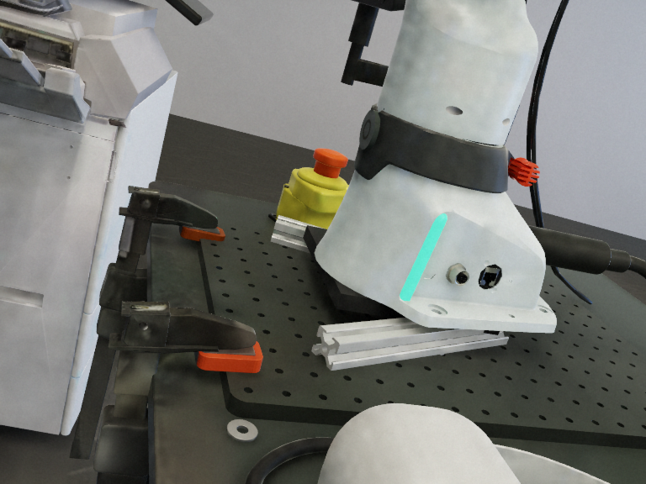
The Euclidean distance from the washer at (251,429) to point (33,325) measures 42.8 inches.
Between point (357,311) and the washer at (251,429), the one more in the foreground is the washer at (251,429).
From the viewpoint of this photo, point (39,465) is 54.7 inches away.
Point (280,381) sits 16.7 inches from the camera.
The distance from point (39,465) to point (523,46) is 53.1 inches.
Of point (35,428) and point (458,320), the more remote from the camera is point (35,428).
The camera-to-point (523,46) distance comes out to 18.6 inches.
